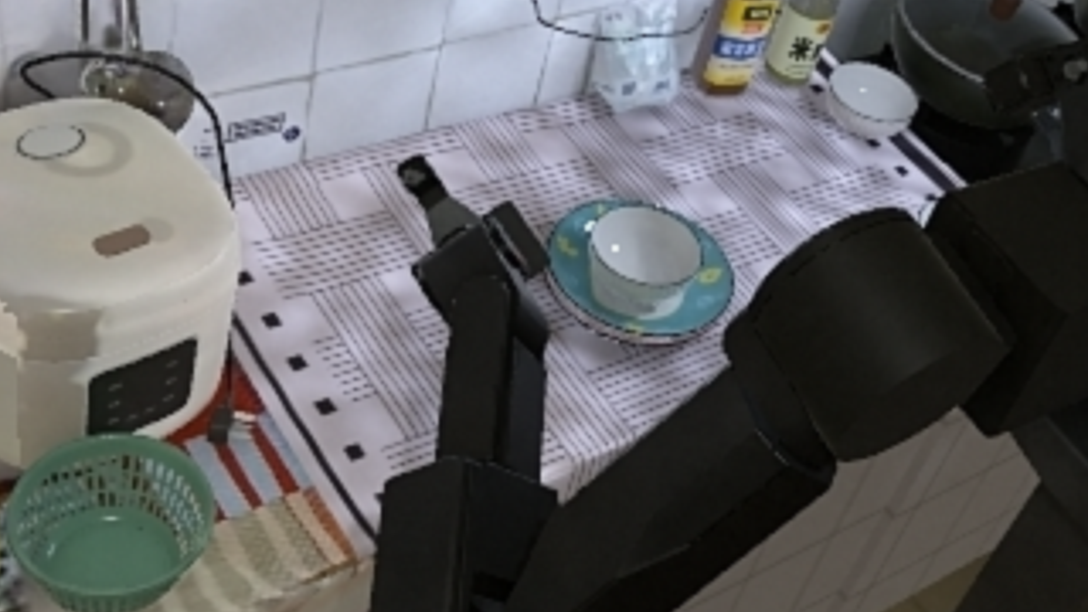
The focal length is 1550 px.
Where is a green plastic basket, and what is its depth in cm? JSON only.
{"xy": [127, 549], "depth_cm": 124.9}
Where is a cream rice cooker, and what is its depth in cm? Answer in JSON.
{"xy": [117, 219], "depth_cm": 122.0}
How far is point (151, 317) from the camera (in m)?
1.200
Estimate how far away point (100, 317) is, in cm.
116.6
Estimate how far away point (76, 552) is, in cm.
123.5
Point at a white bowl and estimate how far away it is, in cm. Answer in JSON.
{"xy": [661, 263], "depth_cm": 161.3}
